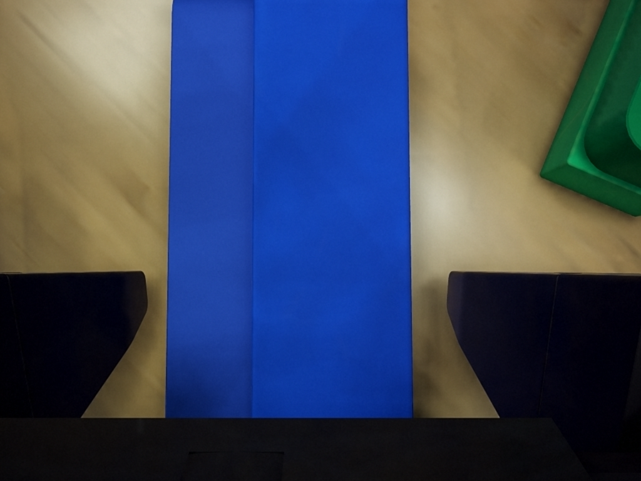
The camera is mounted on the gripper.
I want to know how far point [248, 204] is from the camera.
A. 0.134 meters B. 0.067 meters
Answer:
A
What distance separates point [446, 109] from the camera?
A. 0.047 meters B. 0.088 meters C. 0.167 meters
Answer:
C
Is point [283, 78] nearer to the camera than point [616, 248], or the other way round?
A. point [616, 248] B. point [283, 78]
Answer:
B
